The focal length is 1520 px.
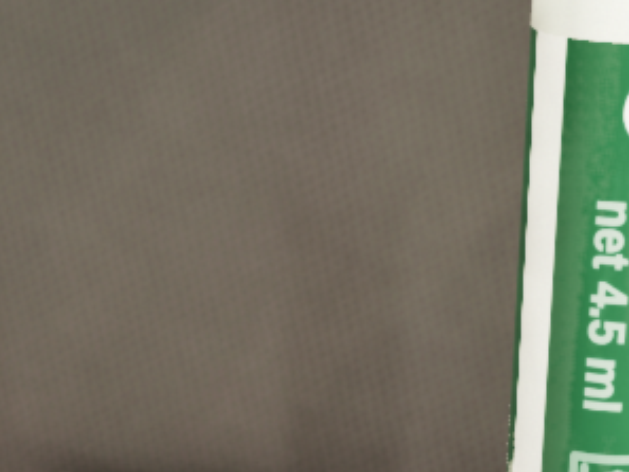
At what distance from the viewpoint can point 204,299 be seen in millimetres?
240

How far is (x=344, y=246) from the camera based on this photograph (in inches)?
9.37

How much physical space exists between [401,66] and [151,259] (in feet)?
0.162

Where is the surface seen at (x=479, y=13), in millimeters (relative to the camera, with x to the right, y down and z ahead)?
(25, -34, 230)

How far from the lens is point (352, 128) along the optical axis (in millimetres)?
234

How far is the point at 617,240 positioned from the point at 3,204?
122mm

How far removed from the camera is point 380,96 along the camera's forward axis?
0.763ft

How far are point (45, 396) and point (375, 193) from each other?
6.3 centimetres

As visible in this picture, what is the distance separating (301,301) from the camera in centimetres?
24.0

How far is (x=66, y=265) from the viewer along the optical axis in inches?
9.42

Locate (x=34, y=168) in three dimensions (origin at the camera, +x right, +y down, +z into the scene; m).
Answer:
(-0.044, -0.011, 0.236)

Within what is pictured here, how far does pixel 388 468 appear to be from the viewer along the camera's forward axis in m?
0.246

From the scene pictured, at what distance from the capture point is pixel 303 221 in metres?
0.237
